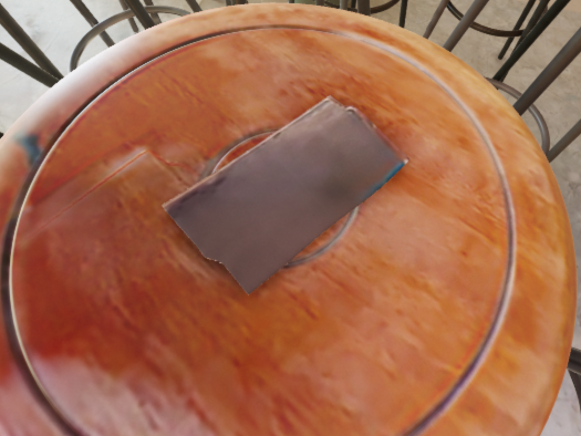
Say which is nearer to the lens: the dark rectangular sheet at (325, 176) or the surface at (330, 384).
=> surface at (330, 384)
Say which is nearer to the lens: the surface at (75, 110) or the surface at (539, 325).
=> surface at (539, 325)
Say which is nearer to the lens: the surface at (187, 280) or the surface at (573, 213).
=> surface at (187, 280)
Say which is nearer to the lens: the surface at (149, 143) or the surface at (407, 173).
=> surface at (407, 173)
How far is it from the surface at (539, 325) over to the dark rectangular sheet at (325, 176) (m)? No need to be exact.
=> 0.13
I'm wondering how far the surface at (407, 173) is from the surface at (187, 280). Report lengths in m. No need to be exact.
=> 0.13
